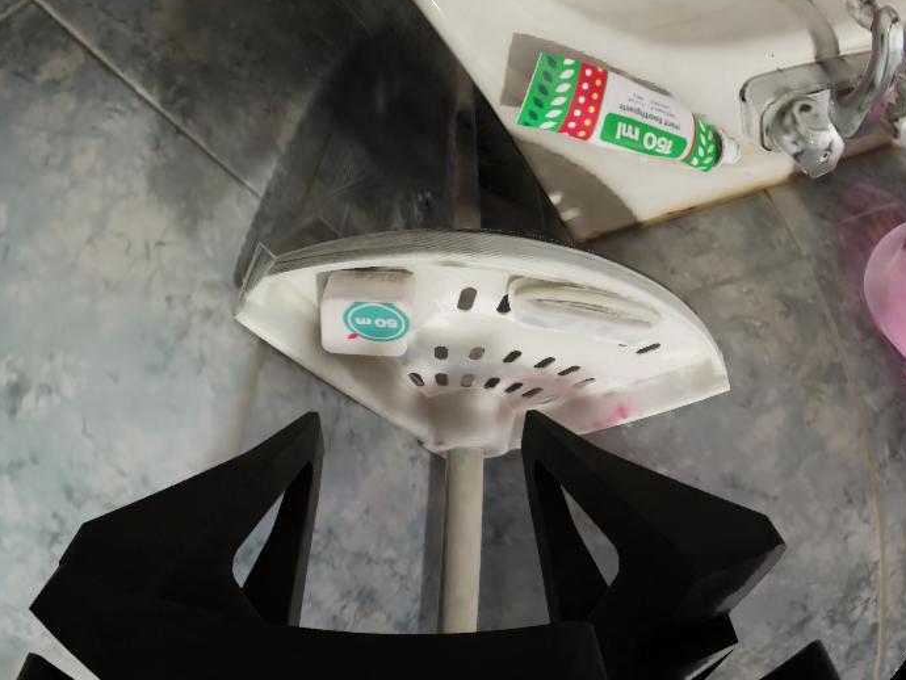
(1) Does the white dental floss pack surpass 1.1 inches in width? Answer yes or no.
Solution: yes
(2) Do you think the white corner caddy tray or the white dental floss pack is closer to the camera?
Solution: the white dental floss pack
